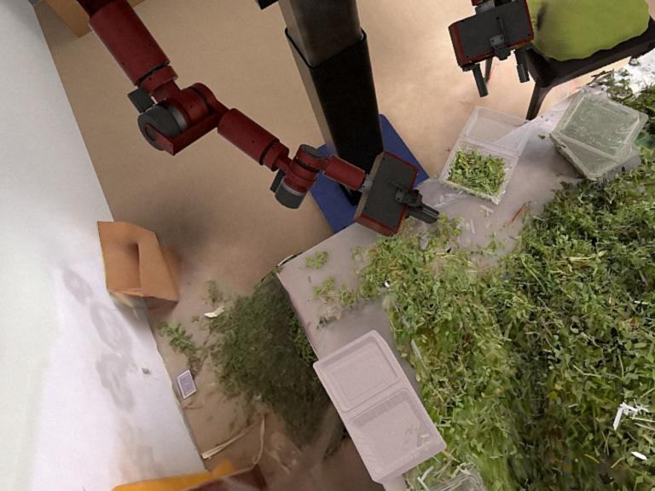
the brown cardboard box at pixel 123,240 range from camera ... 1891 mm
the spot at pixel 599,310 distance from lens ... 806 mm
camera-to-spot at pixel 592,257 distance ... 867 mm
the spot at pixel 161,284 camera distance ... 1899 mm
